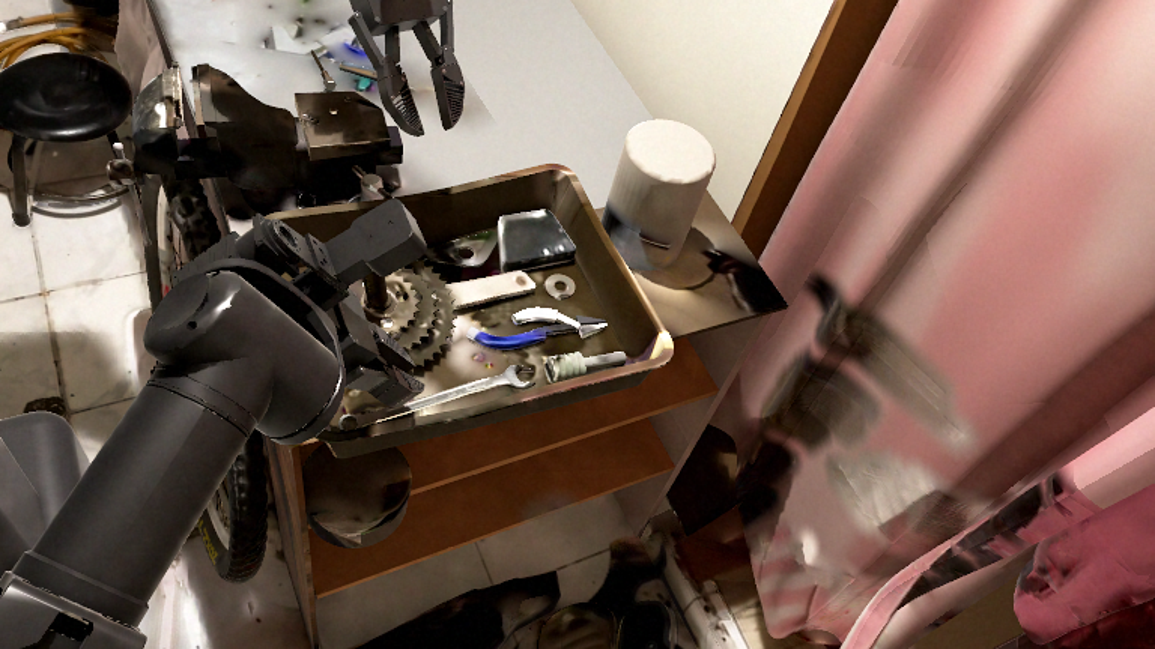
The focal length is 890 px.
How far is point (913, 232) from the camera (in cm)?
102.3
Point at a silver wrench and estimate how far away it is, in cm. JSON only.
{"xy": [512, 382], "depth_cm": 97.2}
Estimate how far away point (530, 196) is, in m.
1.10
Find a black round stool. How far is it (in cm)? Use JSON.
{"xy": [51, 111], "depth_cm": 176.8}
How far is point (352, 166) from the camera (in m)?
1.09
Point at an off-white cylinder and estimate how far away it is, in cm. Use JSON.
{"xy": [671, 173], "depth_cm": 100.3}
